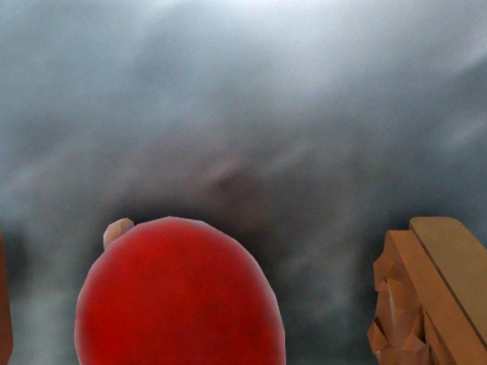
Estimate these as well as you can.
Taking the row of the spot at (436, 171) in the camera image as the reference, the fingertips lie below it.
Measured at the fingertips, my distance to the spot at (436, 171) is 2.5 centimetres.
